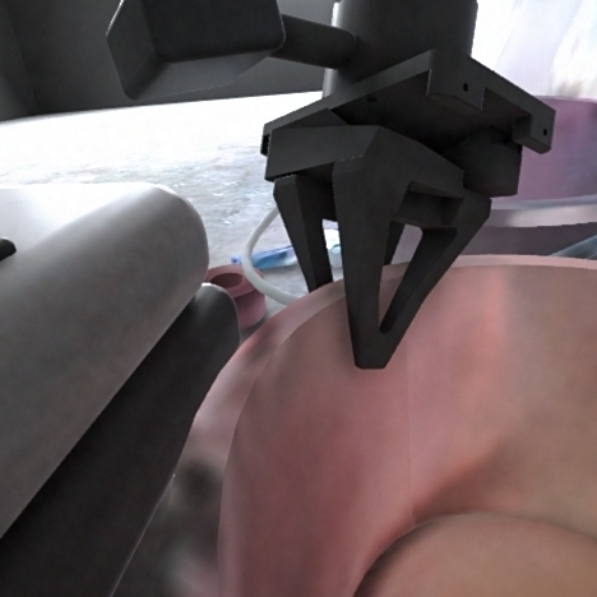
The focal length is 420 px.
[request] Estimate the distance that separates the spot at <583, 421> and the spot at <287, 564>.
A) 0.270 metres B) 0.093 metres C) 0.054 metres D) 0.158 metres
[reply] D) 0.158 metres
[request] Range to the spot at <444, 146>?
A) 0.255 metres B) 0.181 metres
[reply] B) 0.181 metres
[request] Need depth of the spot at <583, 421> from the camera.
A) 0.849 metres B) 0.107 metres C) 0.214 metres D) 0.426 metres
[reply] C) 0.214 metres
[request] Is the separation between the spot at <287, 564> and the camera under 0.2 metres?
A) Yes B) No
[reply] A) Yes
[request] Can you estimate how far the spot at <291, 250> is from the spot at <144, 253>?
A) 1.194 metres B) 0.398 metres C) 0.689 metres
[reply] B) 0.398 metres
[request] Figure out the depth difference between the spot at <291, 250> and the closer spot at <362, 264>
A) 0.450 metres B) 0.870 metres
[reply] A) 0.450 metres
